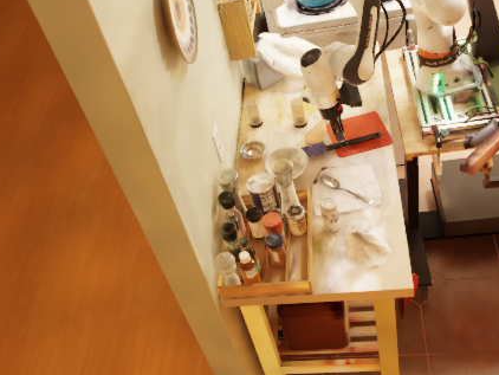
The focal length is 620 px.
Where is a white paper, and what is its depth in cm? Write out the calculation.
Location: (361, 183)
Opposite edges: (312, 192), (378, 183)
Apparent span = sqrt((378 - 312)^2 + (192 - 183)^2) = 67 px
True span ≈ 20.7 cm
Depth = focal length * true span / apparent span = 620 * 20.7 / 67 = 191.6 cm
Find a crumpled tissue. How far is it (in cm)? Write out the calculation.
Location: (367, 249)
Opposite edges: (345, 242), (387, 258)
Apparent span = sqrt((387 - 345)^2 + (258 - 242)^2) = 45 px
True span ≈ 12.6 cm
Depth = focal length * true span / apparent span = 620 * 12.6 / 45 = 173.6 cm
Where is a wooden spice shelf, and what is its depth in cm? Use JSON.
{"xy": [238, 43], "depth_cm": 219.2}
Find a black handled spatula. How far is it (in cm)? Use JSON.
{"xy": [318, 150], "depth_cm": 208.6}
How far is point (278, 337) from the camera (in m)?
2.28
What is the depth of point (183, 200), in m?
1.53
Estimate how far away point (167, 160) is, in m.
1.43
